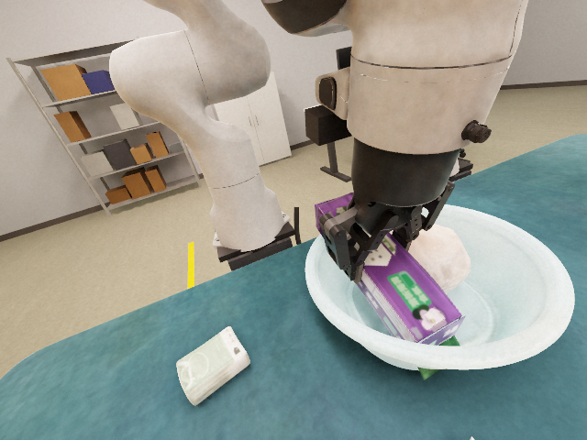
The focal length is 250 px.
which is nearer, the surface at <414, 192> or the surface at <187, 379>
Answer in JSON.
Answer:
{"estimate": "surface at <414, 192>"}
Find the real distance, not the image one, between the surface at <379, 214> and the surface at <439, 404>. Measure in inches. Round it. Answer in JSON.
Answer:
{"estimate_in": 8}
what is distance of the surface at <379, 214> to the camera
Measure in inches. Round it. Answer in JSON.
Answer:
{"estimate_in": 8}
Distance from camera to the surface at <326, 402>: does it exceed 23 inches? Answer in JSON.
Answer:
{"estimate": false}
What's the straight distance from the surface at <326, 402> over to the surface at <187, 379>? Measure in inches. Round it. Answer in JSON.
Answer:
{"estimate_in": 6}
